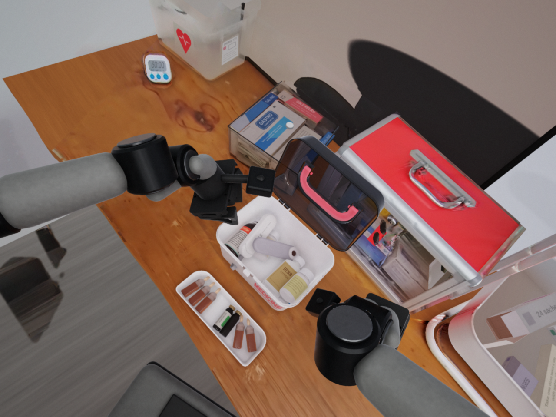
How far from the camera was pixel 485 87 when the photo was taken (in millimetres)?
645

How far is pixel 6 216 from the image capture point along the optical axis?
0.346m

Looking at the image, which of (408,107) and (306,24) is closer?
(408,107)

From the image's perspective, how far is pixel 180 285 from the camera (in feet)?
2.285

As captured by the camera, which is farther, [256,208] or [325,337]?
[256,208]

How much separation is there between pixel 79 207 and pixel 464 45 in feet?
2.318

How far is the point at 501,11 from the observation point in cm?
57.6

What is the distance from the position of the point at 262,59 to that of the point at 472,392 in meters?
1.024

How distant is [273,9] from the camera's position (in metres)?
0.930

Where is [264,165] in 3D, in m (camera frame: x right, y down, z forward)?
(-0.034, -0.107, 0.832)

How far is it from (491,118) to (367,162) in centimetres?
26.9

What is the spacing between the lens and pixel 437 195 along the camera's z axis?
63.0 cm

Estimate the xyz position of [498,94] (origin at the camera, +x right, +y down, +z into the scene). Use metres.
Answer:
(0.418, -0.217, 0.635)

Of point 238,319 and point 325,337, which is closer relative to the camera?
point 325,337

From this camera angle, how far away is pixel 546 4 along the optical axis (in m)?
0.532

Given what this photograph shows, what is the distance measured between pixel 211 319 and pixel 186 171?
14.55 inches

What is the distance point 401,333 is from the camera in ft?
1.593
